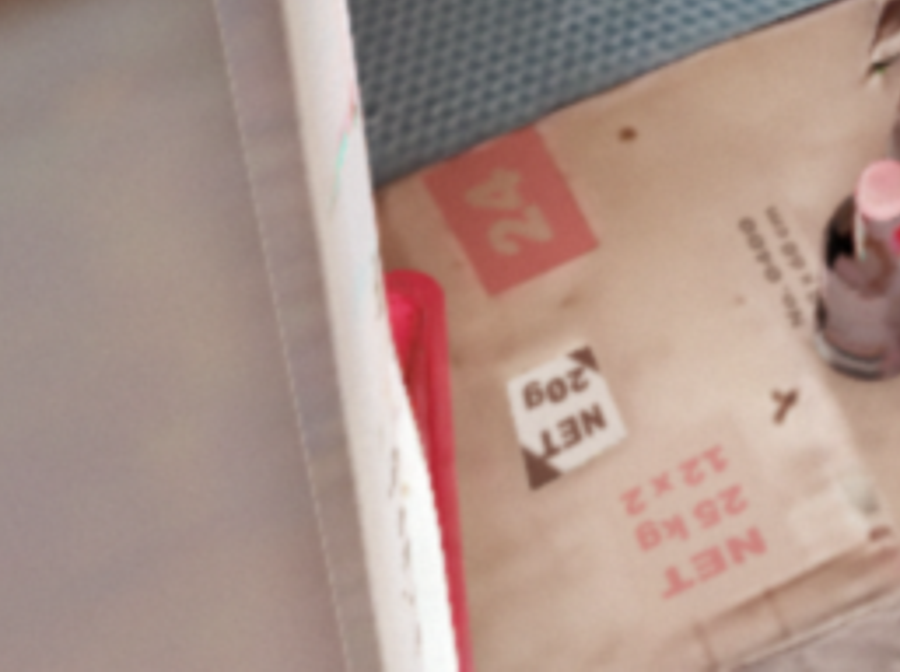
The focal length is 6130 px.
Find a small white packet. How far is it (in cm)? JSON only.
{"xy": [576, 421], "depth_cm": 348.8}
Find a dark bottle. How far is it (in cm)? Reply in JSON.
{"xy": [870, 271], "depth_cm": 338.9}
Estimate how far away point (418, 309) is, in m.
3.46
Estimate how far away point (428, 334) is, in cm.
343.6
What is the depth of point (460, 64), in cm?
363.0
